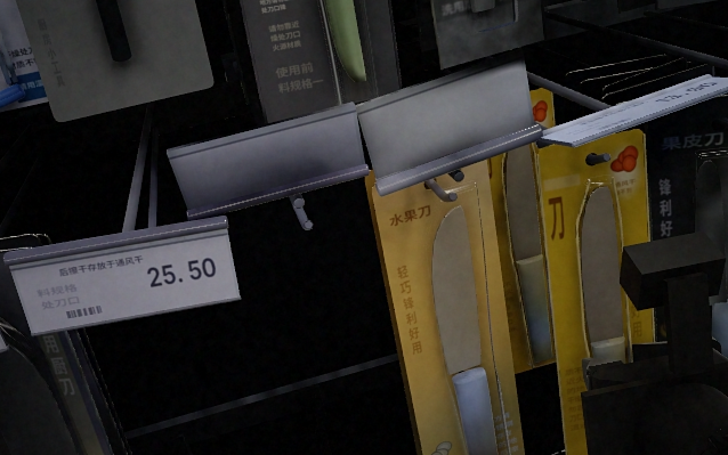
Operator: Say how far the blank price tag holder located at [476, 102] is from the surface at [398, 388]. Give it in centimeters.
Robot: 64.6cm.
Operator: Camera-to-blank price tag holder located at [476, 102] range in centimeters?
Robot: 39.0cm.
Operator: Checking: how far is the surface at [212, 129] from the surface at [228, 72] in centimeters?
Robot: 8.6cm.
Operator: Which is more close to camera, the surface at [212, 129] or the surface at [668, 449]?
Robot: The surface at [668, 449].
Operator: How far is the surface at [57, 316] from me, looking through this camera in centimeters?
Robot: 38.3cm.
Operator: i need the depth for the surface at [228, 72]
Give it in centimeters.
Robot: 74.7cm.
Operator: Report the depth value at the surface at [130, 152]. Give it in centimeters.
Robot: 80.5cm.
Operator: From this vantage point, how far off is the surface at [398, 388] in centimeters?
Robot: 98.3cm.
